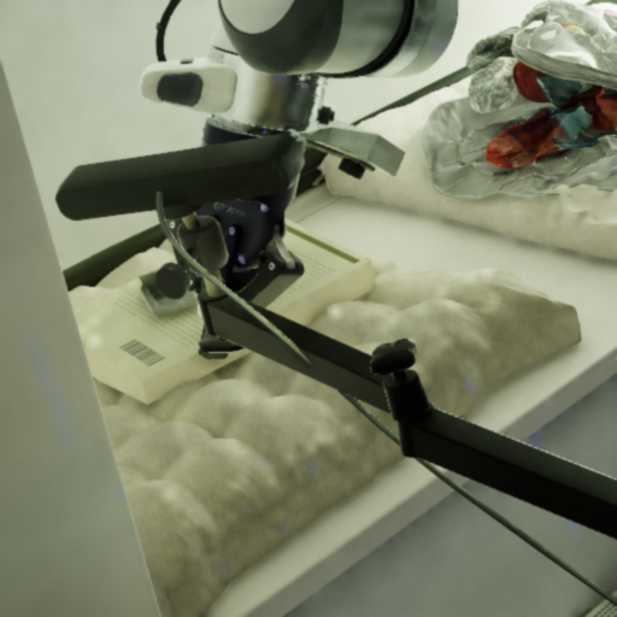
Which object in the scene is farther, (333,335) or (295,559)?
(333,335)

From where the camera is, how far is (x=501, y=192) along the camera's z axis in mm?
1593

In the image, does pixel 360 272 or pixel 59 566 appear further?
pixel 360 272

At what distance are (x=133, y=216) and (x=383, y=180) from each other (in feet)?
0.845

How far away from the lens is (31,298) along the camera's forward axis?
102.2cm

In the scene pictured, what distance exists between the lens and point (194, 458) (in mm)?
1215

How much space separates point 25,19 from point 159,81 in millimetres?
306

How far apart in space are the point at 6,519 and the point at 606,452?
1.858 ft

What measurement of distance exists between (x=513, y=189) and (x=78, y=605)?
2.187 ft

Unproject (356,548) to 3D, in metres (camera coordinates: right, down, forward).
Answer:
(0.033, 0.164, 1.220)

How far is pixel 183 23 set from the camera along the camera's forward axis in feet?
5.370

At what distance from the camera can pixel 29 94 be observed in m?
1.536

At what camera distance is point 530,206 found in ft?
5.163

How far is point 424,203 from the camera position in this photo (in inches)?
67.05

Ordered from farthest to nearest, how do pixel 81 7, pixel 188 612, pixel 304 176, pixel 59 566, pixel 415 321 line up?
pixel 304 176, pixel 81 7, pixel 415 321, pixel 188 612, pixel 59 566

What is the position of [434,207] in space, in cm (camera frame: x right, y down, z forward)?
(12.0, -9.6, 169.6)

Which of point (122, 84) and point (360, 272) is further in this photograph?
point (122, 84)

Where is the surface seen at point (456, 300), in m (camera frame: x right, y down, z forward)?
(0.113, -0.006, 1.363)

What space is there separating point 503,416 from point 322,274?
0.637 feet

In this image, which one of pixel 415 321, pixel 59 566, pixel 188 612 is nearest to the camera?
pixel 59 566

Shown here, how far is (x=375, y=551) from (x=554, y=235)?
0.428 m

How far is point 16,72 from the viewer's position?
1523mm

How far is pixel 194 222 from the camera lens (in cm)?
121.5
